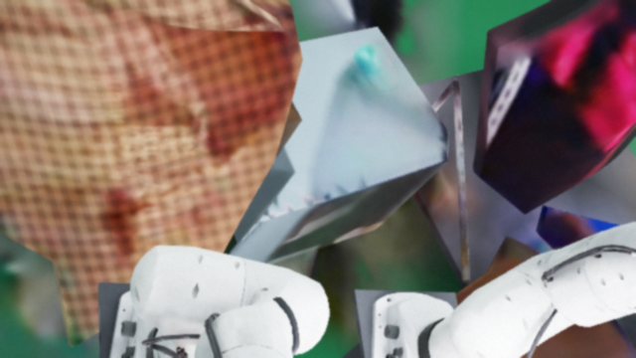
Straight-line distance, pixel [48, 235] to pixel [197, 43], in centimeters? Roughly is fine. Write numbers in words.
Fifty-two centimetres.
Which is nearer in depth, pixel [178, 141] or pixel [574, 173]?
Pixel [178, 141].
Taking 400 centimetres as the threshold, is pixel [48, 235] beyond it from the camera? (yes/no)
No.
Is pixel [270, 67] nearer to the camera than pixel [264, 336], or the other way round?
Pixel [264, 336].
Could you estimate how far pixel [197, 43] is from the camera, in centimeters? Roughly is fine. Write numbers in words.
One hundred eighty centimetres.
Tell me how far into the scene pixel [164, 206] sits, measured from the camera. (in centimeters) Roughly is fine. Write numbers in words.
One hundred ninety-three centimetres.
